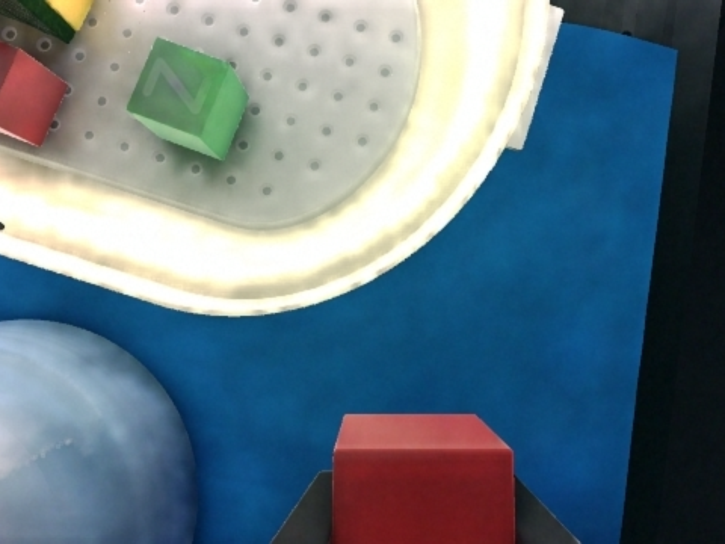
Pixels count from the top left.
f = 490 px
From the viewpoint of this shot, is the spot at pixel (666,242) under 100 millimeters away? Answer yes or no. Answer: No
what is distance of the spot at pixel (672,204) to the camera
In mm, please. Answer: 208
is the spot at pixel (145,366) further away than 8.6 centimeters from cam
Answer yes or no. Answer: Yes
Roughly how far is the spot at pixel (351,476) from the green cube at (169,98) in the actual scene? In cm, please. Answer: 15.4
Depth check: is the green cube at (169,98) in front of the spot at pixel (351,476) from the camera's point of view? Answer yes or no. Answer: No
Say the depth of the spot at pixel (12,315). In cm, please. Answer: 21.0
